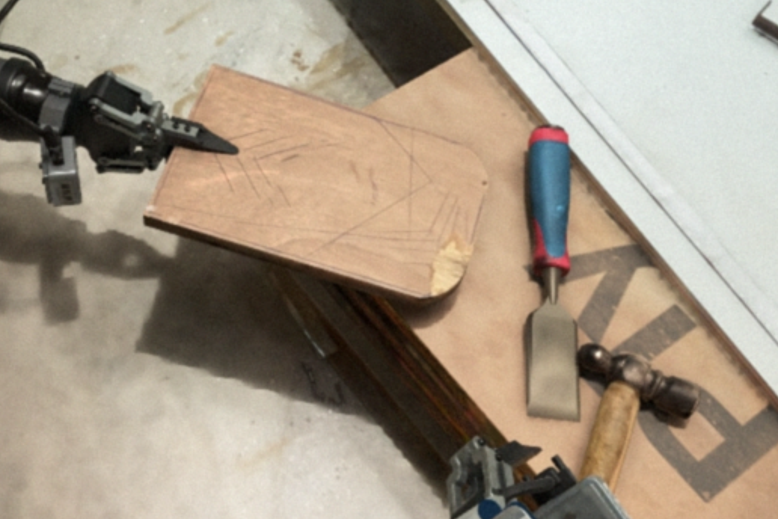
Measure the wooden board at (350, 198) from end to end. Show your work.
Actual size ≈ 23.3 cm
Opposite edges: (200, 150), (476, 238)
Apparent size = √((476 − 200)² + (238 − 150)²) = 290 px
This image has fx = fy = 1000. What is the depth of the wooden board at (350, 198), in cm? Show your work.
Depth = focal length × actual size ÷ apparent size = 1000 × 23.3 ÷ 290 = 80.3 cm
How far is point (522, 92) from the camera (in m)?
0.888
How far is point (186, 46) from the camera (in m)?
1.080
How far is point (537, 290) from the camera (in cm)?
80.8
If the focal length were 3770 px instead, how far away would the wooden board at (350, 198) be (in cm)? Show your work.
Depth = focal length × actual size ÷ apparent size = 3770 × 23.3 ÷ 290 = 302.9 cm
